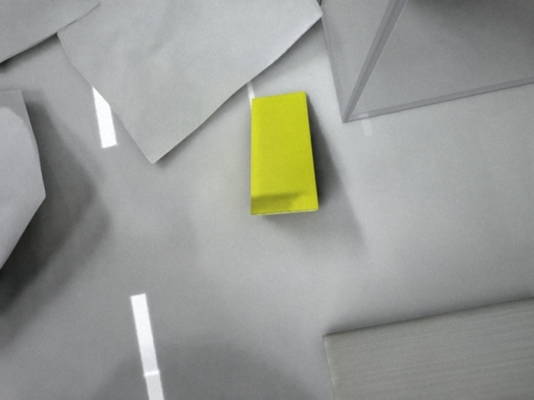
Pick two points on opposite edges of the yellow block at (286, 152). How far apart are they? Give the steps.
Actual span ~ 2.9 cm
Edges: (251, 155), (312, 150)
Apparent span = sqrt((312 - 251)**2 + (155 - 150)**2) = 61 px
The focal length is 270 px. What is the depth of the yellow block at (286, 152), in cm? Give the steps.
Depth = focal length * actual span / apparent span = 270 * 2.9 / 61 = 12.8 cm
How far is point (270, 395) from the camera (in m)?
0.136
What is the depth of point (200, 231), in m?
0.147
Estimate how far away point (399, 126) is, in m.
0.136
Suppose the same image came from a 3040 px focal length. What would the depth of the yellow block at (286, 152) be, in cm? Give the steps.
Depth = focal length * actual span / apparent span = 3040 * 2.9 / 61 = 144.5 cm
